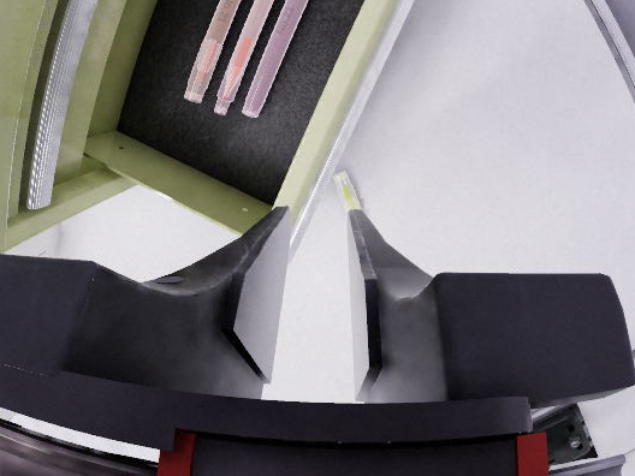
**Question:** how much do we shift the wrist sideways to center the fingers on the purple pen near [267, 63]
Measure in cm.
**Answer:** left by 3 cm

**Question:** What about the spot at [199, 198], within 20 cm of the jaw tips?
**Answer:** yes

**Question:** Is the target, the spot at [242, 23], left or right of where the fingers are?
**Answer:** left

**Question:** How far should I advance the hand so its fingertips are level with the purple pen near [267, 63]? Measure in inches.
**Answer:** ~5 in

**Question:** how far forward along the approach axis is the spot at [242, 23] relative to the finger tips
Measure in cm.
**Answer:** ~14 cm

